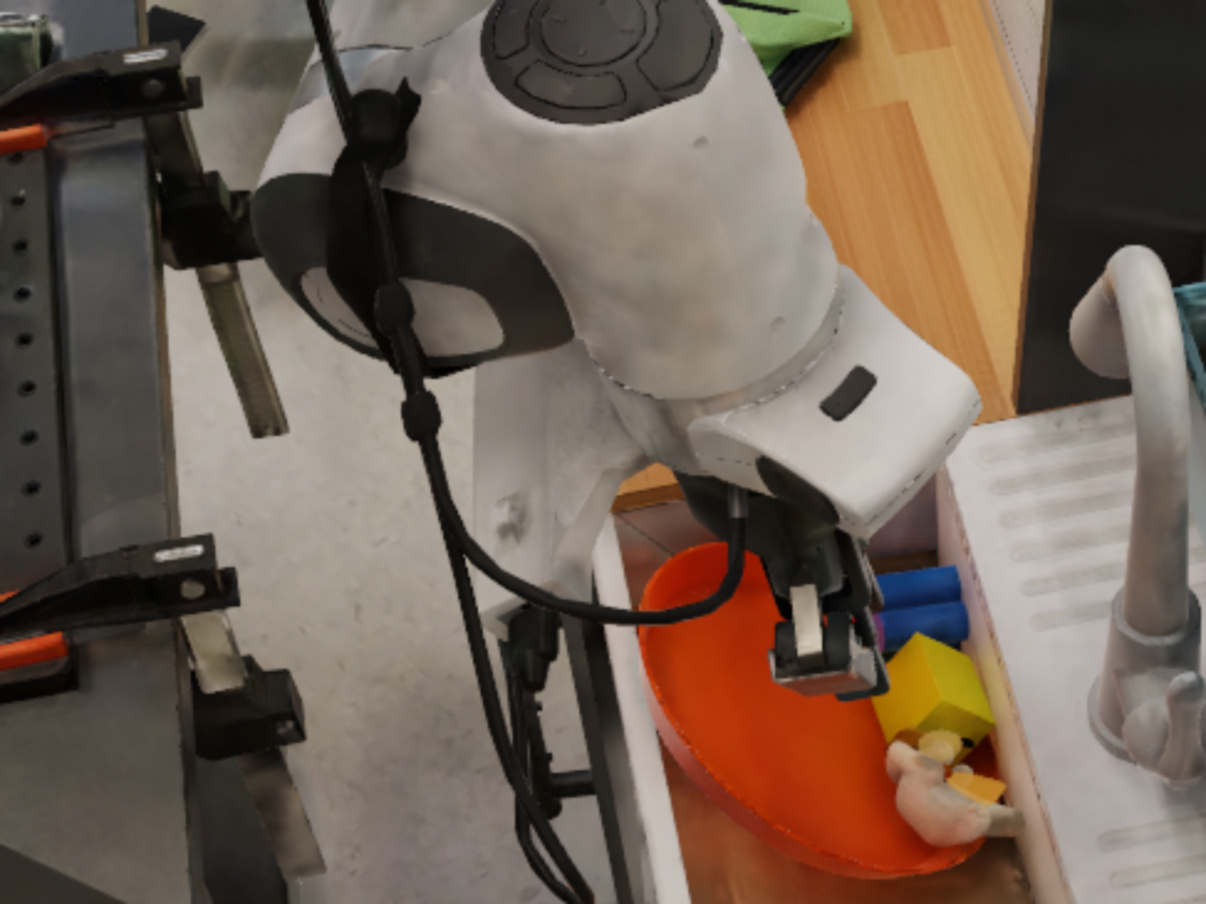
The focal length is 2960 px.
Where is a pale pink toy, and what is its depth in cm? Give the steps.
Location: (919, 796)
Edge pixels: (907, 821), (973, 772)
Apparent size = √((973 − 907)² + (821 − 772)²) = 82 px
Physical size ≈ 3.6 cm
Distance = focal length × physical size / apparent size = 2960 × 3.6 / 82 = 130.0 cm
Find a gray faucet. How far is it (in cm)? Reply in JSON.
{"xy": [1135, 325], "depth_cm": 106.3}
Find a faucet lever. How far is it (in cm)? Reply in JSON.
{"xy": [1187, 702], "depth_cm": 110.9}
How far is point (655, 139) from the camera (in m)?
0.869
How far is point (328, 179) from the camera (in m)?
0.922
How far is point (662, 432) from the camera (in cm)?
98.2
